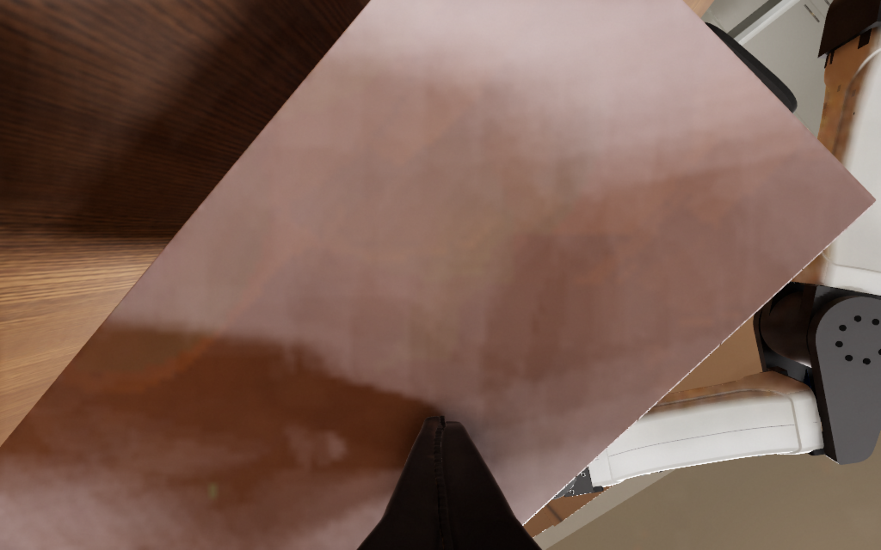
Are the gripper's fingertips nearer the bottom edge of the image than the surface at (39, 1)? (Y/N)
Y
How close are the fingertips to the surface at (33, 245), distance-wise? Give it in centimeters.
17.6 centimeters
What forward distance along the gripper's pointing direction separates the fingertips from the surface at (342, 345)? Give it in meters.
0.010 meters
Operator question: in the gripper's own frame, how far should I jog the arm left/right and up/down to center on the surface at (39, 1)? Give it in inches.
left 3.5 inches, then up 3.2 inches
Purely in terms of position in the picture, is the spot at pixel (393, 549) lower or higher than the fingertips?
lower
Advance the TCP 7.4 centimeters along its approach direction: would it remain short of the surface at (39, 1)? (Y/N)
N
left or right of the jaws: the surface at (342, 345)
left
